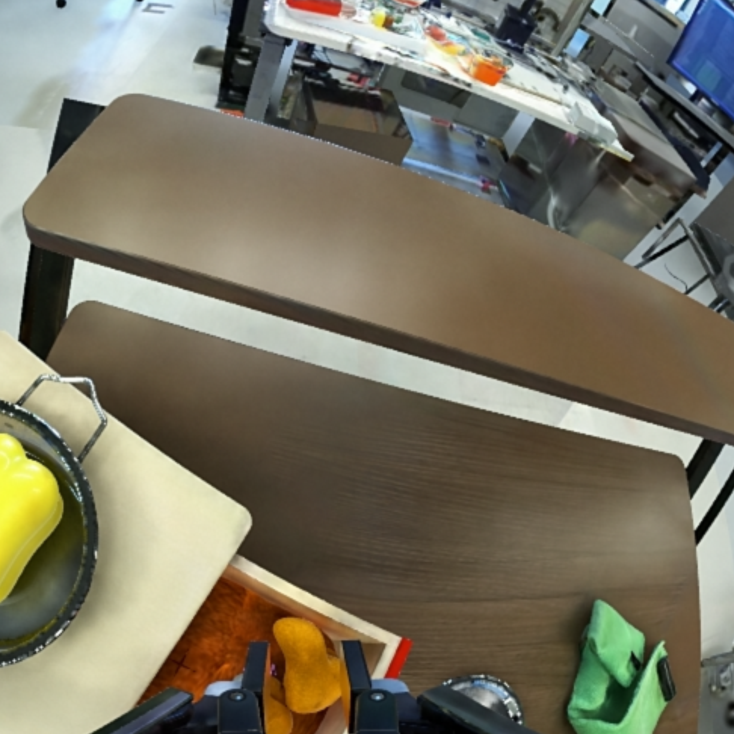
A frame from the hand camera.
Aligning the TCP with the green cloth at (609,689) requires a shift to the right.
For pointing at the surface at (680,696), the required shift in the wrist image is down.
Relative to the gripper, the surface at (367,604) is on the right.
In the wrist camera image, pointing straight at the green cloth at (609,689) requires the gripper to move down.
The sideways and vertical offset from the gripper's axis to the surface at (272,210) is 0.7 inches to the left and 8.2 inches up.
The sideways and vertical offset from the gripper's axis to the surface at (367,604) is 1.6 inches to the right and 1.3 inches down.
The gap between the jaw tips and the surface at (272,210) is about 8.8 inches.
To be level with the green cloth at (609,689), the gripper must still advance 4.5 inches.
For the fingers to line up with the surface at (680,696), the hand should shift 13.8 inches to the right.
